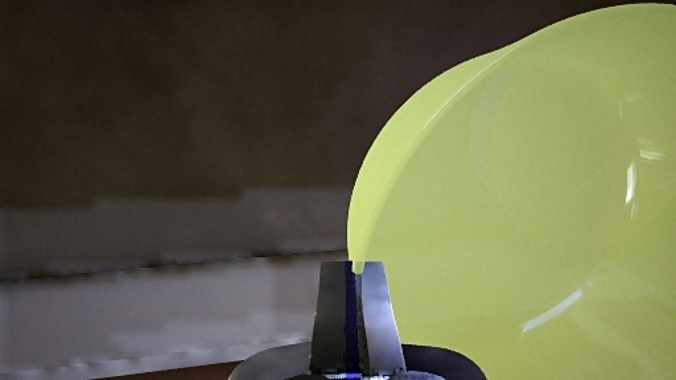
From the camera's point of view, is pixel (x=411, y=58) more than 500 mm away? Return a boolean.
False
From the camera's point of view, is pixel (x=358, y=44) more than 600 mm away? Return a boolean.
False
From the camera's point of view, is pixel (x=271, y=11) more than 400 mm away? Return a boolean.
False
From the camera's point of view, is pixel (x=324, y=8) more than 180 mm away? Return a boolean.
True
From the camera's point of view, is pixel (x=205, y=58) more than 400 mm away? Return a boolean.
False
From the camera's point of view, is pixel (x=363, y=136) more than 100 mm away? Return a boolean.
True
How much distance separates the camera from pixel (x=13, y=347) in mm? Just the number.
204
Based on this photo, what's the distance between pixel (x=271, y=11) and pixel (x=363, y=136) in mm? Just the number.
86
